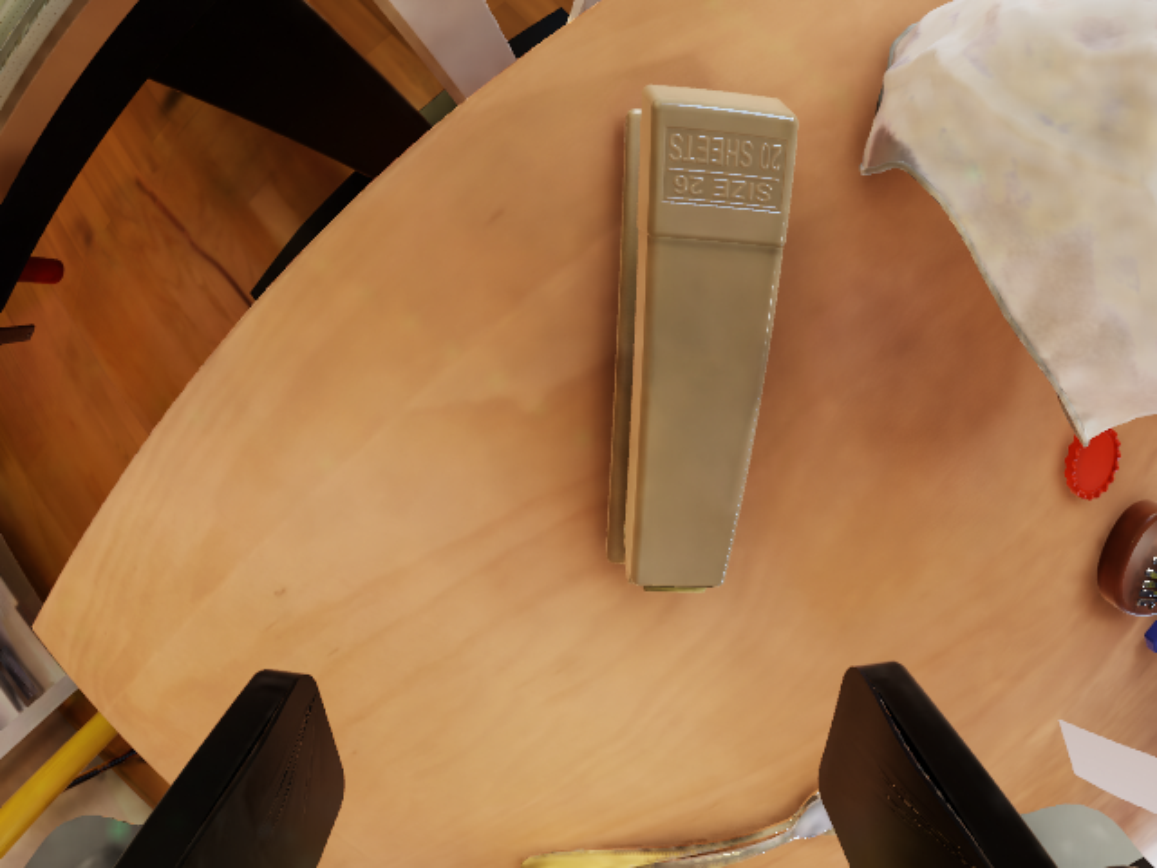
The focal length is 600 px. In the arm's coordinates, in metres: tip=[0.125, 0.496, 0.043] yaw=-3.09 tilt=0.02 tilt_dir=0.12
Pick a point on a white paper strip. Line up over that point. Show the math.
White paper strip: at (1110, 776)
Going straight down, the gripper lands at: (587, 461)
Offset right in the image ~ 0.281 m
Offset up in the image ~ -0.170 m
Image right, in the arm's axes = (cos(yaw), sin(yaw)) = (cos(-3.09), sin(-3.09)) = (-0.999, -0.052)
Image up, in the arm's axes = (-sin(yaw), cos(yaw)) = (0.052, -0.999)
Move = offset right * image right + offset up * image up = 0.281 * (-0.999, -0.052) + (-0.170) * (0.052, -0.999) = (-0.290, 0.155) m
New position = tip + move = (0.125, 0.496) + (-0.290, 0.155) = (-0.165, 0.651) m
Length of the move = sqrt((-0.290)**2 + 0.155**2) = 0.329 m
Lined up before the move (within 0.02 m)? 0.329 >= 0.02, so no
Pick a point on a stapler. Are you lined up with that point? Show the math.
Stapler: at (702, 176)
Going straight down, the gripper lands at: (587, 461)
Offset right in the image ~ 0.024 m
Offset up in the image ~ 0.077 m
Image right, in the arm's axes = (cos(yaw), sin(yaw)) = (cos(-3.09), sin(-3.09)) = (-0.999, -0.052)
Image up, in the arm's axes = (-sin(yaw), cos(yaw)) = (0.052, -0.999)
Move = offset right * image right + offset up * image up = 0.024 * (-0.999, -0.052) + 0.077 * (0.052, -0.999) = (-0.020, -0.078) m
New position = tip + move = (0.125, 0.496) + (-0.020, -0.078) = (0.105, 0.418) m
Length of the move = sqrt((-0.020)**2 + (-0.078)**2) = 0.081 m
Lined up (within 0.02 m)? 0.081 >= 0.02, so no
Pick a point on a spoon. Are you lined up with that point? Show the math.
Spoon: at (620, 858)
Going straight down, the gripper lands at: (587, 461)
Offset right in the image ~ 0.016 m
Offset up in the image ~ -0.187 m
Image right, in the arm's axes = (cos(yaw), sin(yaw)) = (cos(-3.09), sin(-3.09)) = (-0.999, -0.052)
Image up, in the arm's axes = (-sin(yaw), cos(yaw)) = (0.052, -0.999)
Move = offset right * image right + offset up * image up = 0.016 * (-0.999, -0.052) + (-0.187) * (0.052, -0.999) = (-0.026, 0.186) m
New position = tip + move = (0.125, 0.496) + (-0.026, 0.186) = (0.099, 0.682) m
Length of the move = sqrt((-0.026)**2 + 0.186**2) = 0.188 m
Lined up (within 0.02 m)? 0.188 >= 0.02, so no
